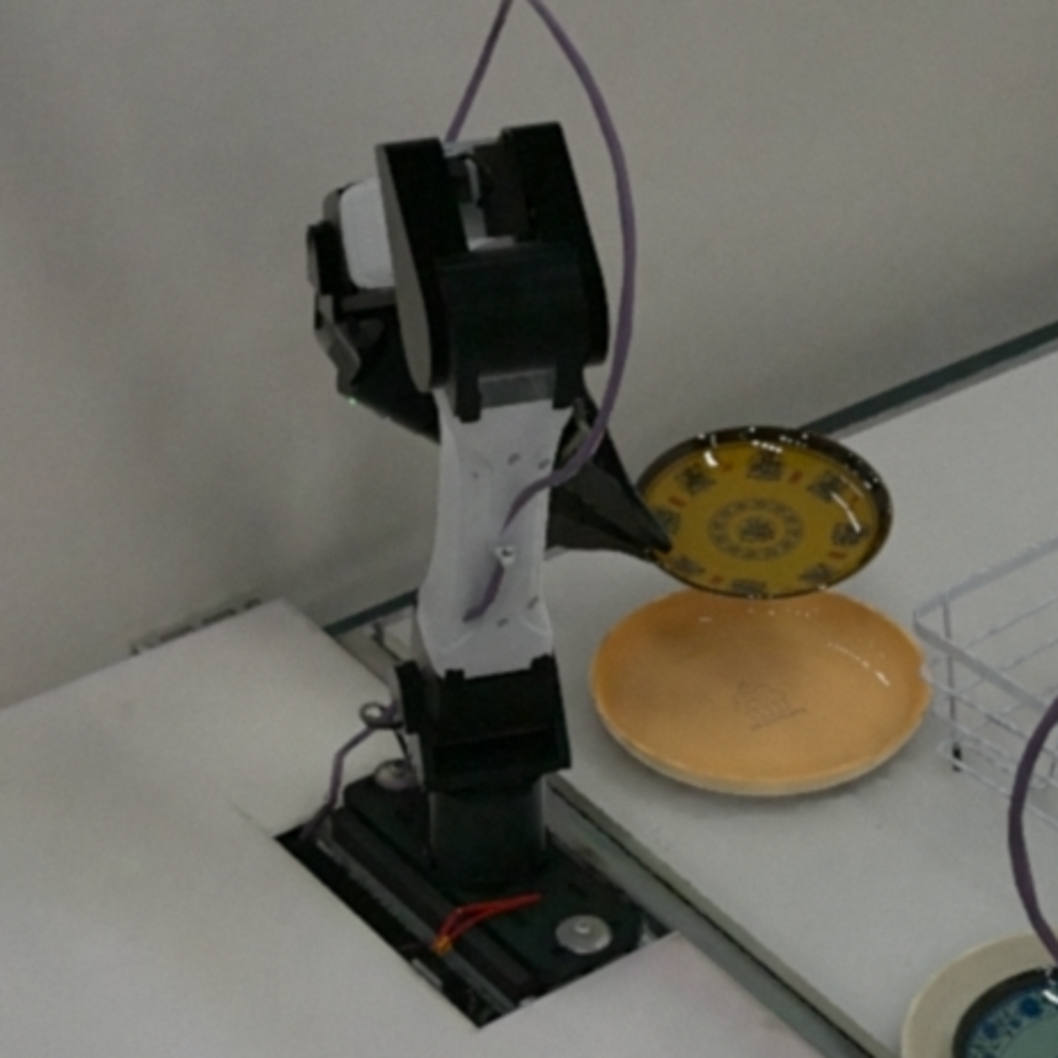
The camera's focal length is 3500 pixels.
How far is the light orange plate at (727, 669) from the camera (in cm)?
203.0
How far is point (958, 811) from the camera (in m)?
1.972
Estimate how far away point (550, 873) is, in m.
1.907
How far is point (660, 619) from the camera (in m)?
2.096
